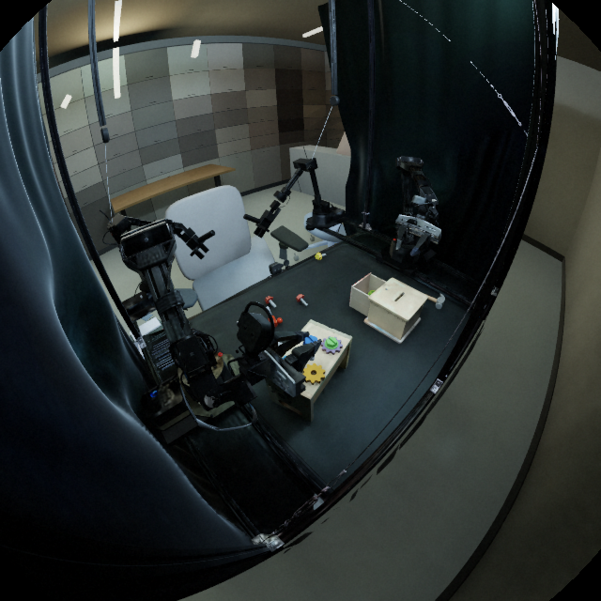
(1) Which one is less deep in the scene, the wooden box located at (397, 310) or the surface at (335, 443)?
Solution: surface at (335, 443)
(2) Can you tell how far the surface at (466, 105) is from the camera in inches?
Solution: 26.8
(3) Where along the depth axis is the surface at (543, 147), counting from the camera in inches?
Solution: 21.2
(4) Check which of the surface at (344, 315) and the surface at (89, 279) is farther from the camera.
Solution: surface at (344, 315)
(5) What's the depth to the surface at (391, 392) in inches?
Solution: 26.6
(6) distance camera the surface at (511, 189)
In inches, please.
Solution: 28.2
